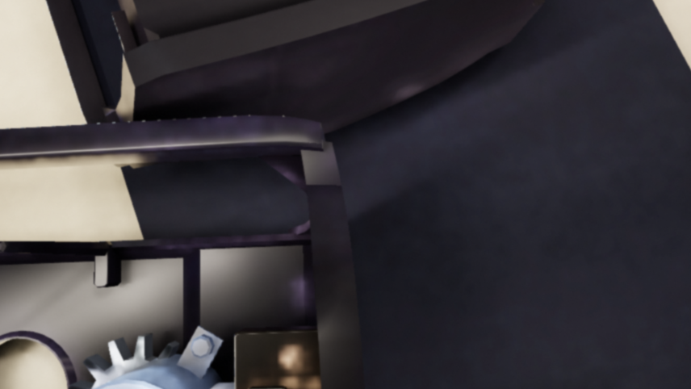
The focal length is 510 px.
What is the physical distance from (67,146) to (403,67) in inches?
2.98

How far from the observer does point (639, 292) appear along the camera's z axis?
142 millimetres

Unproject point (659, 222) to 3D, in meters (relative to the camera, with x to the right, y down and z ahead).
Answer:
(0.087, 0.008, 0.145)

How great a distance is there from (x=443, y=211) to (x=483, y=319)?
3.2 centimetres

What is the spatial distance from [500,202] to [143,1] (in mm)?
105

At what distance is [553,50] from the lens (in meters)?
0.15

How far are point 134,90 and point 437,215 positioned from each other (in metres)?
0.09

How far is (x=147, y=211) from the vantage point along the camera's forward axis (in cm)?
15.2

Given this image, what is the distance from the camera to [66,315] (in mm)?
138

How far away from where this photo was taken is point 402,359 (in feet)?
0.47

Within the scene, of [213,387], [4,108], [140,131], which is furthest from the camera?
[4,108]

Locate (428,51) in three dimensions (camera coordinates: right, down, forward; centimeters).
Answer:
(2.0, -3.4, 12.1)

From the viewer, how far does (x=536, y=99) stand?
15.1 cm

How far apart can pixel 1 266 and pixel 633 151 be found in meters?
0.18

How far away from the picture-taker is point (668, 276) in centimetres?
14.2

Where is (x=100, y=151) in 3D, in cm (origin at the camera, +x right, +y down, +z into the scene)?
(-4.6, -0.8, 9.5)

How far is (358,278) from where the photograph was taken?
0.480 ft

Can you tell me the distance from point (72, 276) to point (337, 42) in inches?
3.90

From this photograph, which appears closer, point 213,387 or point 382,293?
point 213,387

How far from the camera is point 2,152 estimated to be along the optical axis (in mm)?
95

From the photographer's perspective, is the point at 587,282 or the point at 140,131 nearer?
the point at 140,131

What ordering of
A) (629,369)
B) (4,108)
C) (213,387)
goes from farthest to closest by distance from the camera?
(4,108) > (629,369) > (213,387)

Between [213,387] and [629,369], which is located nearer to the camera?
[213,387]
